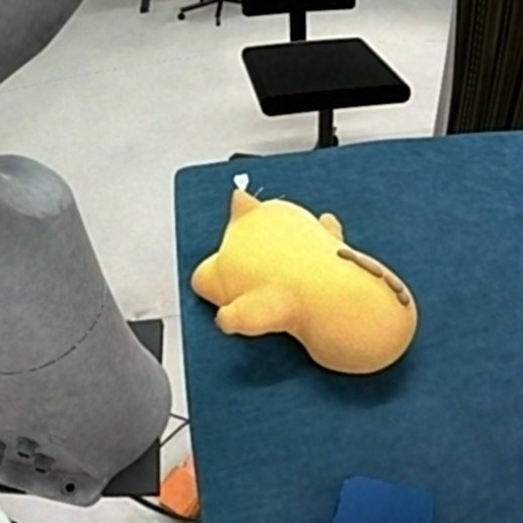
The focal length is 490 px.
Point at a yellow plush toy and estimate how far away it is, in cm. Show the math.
Position in the image: (278, 255)
Opposite edges: (221, 247), (414, 330)
Size in pixels = sqrt((414 - 221)^2 + (330 - 247)^2) = 210 px
Real size ≈ 17.2 cm
Distance from the camera = focal length * real size / size in pixels = 490 * 17.2 / 210 = 40.1 cm
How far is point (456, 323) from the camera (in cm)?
44.0
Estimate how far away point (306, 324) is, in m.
0.376
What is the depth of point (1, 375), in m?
0.258
